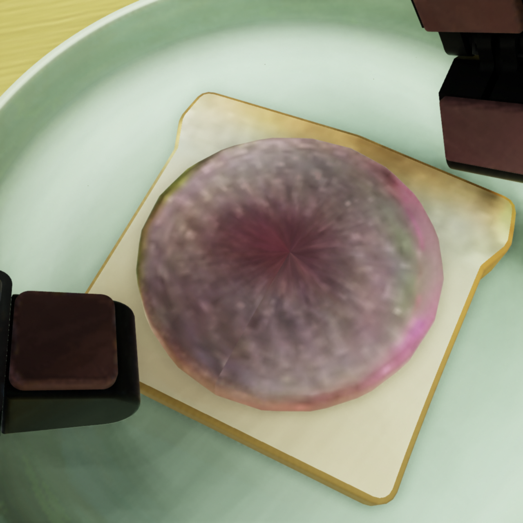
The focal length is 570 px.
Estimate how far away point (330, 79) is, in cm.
20.9
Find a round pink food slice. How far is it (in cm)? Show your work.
Position in the image: (360, 273)
Edges: (136, 274), (443, 274)
Apparent span = 443 - 136 = 307 px
True span ≈ 8.3 cm
Depth = focal length · true span / apparent span = 570 · 8.3 / 307 = 15.4 cm
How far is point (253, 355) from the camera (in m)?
0.144
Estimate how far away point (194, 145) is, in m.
0.182
